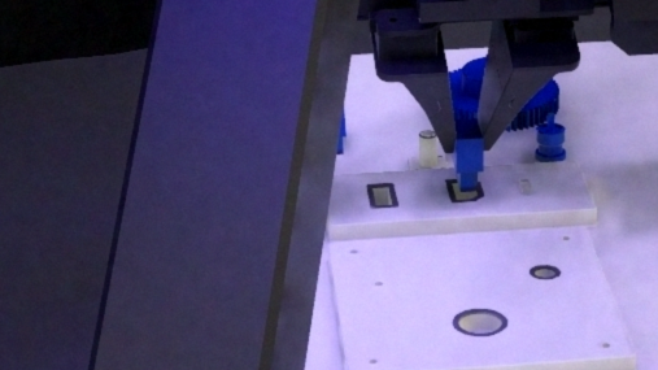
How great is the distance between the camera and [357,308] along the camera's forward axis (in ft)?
2.699

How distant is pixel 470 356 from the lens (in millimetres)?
786

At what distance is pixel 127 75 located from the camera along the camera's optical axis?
3.537 ft

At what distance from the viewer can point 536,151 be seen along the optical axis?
37.83 inches

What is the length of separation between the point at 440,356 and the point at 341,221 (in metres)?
0.122

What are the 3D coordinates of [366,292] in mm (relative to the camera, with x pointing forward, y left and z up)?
(834, -15, -44)

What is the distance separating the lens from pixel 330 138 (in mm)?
469

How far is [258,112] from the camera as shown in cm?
44.7

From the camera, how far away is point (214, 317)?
431 mm

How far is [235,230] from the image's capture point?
43.7 cm

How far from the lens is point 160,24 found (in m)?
0.460

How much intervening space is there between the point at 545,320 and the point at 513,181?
0.126 metres

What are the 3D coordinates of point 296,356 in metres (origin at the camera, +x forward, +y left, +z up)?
(0.449, 0.007, -0.037)

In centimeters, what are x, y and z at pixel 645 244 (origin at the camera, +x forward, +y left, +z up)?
(88.1, -13.6, -2.6)

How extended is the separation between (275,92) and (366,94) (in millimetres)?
589

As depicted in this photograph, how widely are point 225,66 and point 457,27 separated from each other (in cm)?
68.0

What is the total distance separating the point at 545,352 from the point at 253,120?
14.26 inches

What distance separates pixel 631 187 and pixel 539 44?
0.113 metres
